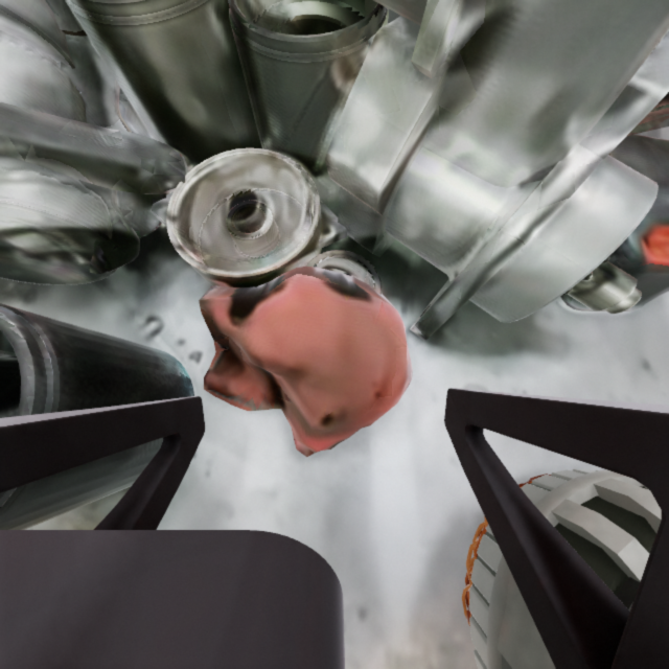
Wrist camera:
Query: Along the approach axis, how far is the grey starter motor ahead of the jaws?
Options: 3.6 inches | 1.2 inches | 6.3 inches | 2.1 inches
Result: 1.2 inches
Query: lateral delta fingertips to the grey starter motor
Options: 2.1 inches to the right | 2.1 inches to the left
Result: 2.1 inches to the right
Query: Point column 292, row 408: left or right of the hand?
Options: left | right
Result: left
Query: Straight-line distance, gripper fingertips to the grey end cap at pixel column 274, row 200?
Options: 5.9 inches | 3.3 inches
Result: 5.9 inches
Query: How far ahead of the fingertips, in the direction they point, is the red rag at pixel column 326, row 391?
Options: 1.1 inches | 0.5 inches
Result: 0.5 inches
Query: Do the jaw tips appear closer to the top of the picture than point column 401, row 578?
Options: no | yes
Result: yes
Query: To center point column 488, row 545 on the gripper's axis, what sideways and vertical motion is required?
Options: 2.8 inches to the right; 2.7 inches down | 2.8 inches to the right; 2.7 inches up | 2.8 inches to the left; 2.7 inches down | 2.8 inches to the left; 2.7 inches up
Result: 2.8 inches to the right; 2.7 inches down
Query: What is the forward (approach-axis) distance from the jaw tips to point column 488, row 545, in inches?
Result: 0.2 inches.
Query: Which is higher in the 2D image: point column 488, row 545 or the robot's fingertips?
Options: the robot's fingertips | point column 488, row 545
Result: the robot's fingertips
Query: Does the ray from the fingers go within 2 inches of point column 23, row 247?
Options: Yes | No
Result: No
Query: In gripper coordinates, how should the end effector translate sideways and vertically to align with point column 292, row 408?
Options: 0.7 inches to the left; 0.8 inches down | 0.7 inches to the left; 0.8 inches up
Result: 0.7 inches to the left; 0.8 inches down
